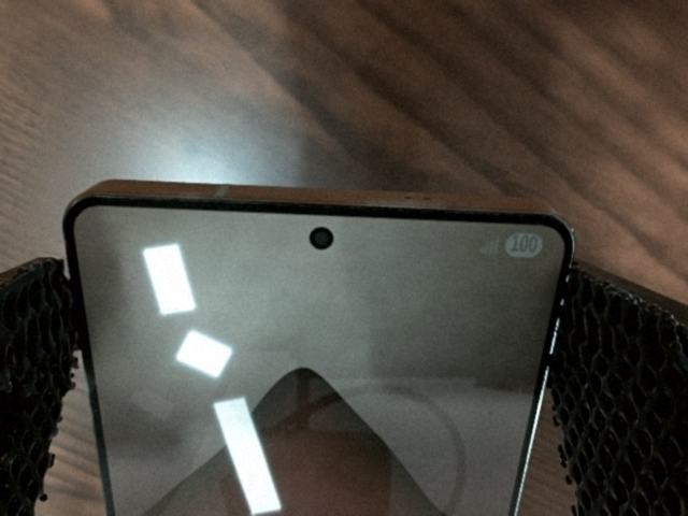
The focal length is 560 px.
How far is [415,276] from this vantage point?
0.282 feet

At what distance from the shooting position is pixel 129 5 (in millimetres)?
163

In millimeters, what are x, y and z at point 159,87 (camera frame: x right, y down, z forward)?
(-57, -53, 173)

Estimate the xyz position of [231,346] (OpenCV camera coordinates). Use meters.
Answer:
(-0.018, 0.014, 0.091)

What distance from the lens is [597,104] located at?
0.172 metres

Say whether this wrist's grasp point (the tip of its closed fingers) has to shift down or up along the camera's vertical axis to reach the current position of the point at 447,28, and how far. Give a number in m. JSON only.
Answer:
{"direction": "up", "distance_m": 0.075}

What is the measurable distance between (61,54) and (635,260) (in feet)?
0.650

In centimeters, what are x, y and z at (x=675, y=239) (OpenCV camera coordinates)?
(11.3, -0.6, 19.0)

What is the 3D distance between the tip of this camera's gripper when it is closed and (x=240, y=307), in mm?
14

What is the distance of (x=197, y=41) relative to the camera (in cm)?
16.7

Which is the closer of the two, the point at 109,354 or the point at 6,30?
the point at 109,354

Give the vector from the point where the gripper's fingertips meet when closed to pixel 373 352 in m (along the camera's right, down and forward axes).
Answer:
(0.009, 0.008, -0.005)

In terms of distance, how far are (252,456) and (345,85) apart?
0.115 meters

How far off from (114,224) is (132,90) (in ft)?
0.350

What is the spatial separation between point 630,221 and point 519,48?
0.230 feet

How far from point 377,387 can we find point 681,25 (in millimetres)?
146

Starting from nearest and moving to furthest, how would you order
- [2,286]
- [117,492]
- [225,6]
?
[2,286]
[117,492]
[225,6]

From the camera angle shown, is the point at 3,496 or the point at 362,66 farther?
the point at 362,66

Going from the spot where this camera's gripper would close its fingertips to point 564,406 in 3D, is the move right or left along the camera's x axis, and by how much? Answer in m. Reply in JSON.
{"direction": "right", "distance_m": 0.038}

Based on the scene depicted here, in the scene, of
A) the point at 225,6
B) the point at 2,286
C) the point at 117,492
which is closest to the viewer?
the point at 2,286

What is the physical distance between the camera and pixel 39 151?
18.1 cm

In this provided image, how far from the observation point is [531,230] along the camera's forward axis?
0.273ft

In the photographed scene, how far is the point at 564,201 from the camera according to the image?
0.608ft

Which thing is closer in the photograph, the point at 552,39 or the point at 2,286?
the point at 2,286

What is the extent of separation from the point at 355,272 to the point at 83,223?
0.041 meters

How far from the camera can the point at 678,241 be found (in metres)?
0.190

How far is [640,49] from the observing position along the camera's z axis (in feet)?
0.543
